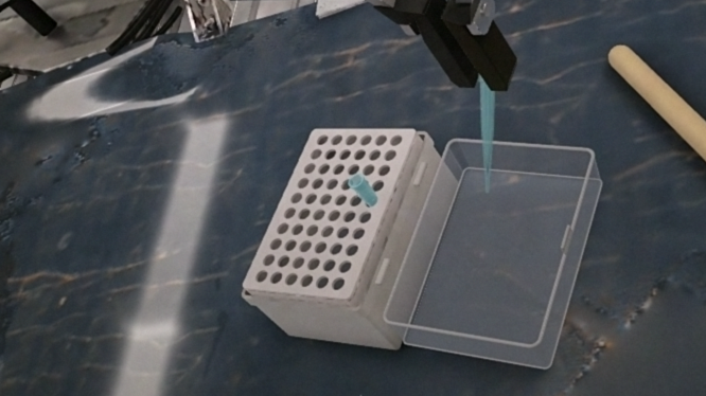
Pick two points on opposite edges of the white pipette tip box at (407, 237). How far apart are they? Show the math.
Actual size ≈ 18.0 cm
Endpoints: (271, 220), (580, 260)
Size in the image = √((580 − 271)² + (260 − 220)²) = 312 px
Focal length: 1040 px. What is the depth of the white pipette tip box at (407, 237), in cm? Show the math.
Depth = focal length × actual size ÷ size in the image = 1040 × 18.0 ÷ 312 = 60.0 cm
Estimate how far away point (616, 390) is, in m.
0.51
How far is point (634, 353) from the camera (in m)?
0.52
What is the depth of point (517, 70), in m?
0.68
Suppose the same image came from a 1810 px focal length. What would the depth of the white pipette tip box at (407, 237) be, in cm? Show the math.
Depth = focal length × actual size ÷ size in the image = 1810 × 18.0 ÷ 312 = 104.4 cm
